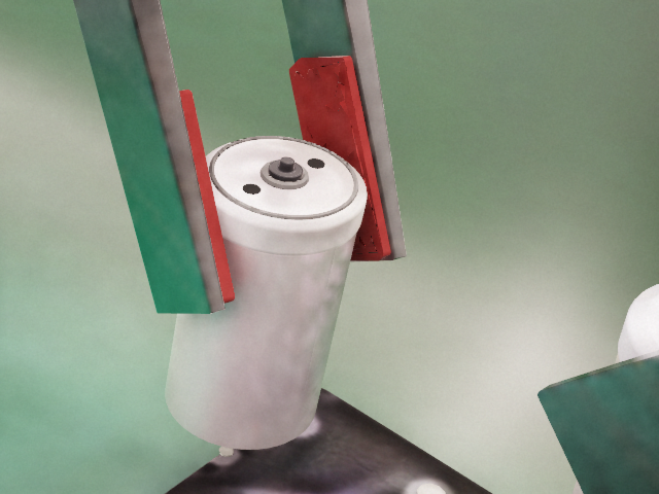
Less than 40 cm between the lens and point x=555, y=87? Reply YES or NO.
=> NO
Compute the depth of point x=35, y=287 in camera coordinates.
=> 48.1 cm
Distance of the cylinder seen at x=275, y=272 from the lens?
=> 36.0 cm
